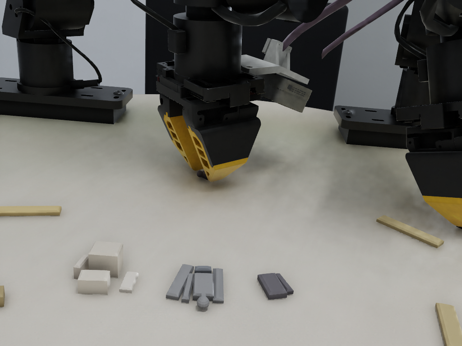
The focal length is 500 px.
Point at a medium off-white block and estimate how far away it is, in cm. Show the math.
Position in the image: (91, 285)
Opposite edges: (77, 282), (109, 282)
Size in pixels = 109 - 77 = 32 px
True size: about 1.9 cm
Distance from the camera = focal length * true size / size in pixels = 500 * 1.9 / 32 = 29.7 cm
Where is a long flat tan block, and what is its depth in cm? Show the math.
Position in the image: (430, 238)
Opposite edges: (378, 217), (441, 245)
Size in pixels = sqrt((441 - 378)^2 + (245 - 217)^2) = 69 px
True size: about 5.3 cm
Distance from the camera = focal length * true size / size in pixels = 500 * 5.3 / 69 = 38.4 cm
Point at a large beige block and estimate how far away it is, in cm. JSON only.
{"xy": [113, 261], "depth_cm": 30.9}
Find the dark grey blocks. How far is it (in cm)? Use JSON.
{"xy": [283, 289], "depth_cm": 30.7}
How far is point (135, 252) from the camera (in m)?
0.343
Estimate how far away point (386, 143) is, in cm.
59.2
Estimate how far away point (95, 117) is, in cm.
59.5
